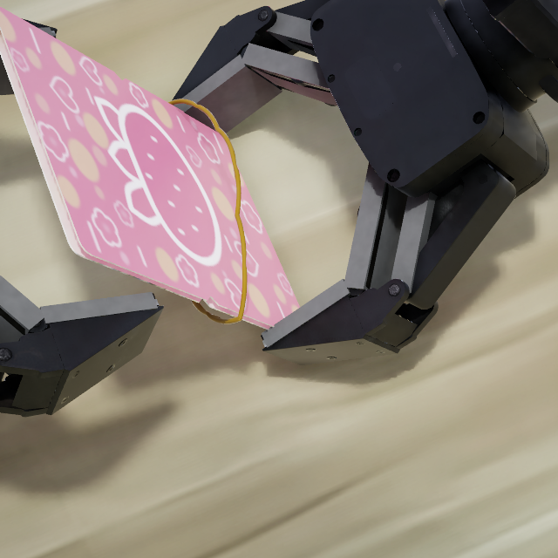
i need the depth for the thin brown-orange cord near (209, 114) around 0.527 metres
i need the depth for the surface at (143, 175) around 0.488 metres
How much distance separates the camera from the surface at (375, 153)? around 0.489 metres
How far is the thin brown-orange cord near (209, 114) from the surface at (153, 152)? around 0.031 metres
